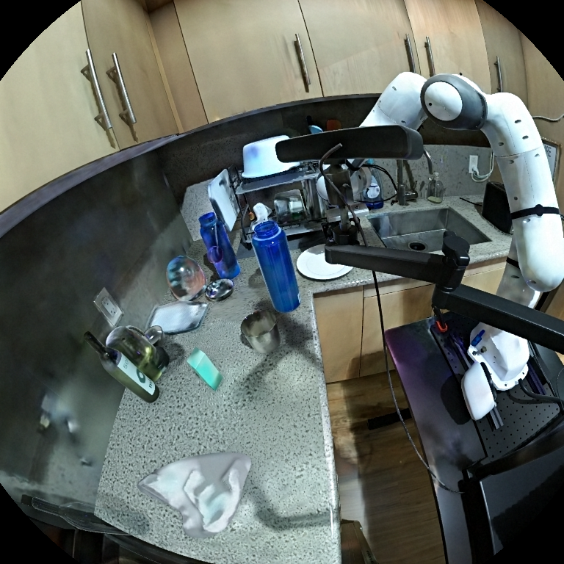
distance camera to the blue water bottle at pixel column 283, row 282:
653 mm.
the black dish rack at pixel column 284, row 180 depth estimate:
972 mm.
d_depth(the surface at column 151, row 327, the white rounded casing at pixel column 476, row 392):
409 mm.
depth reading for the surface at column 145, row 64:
428 mm.
